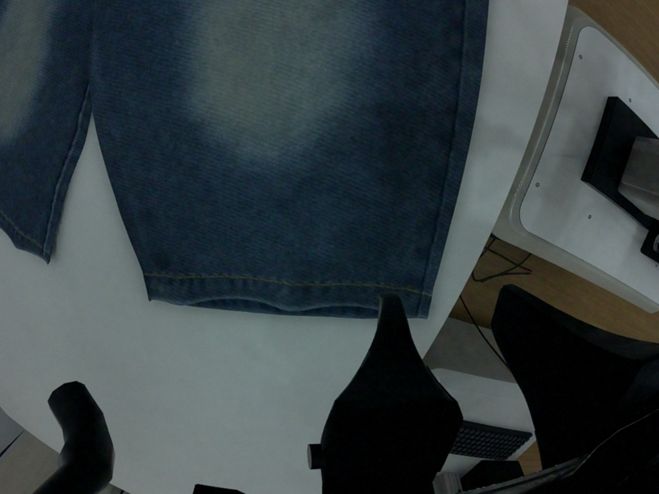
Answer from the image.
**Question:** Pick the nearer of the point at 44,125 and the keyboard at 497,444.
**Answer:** the point at 44,125

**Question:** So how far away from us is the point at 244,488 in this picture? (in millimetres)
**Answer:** 297 mm

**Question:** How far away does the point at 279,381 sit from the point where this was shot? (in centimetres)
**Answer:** 22.4 cm

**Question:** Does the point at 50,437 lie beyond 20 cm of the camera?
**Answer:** yes

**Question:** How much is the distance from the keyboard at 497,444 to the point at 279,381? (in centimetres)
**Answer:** 82.6 cm

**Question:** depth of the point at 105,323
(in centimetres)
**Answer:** 21.8 cm

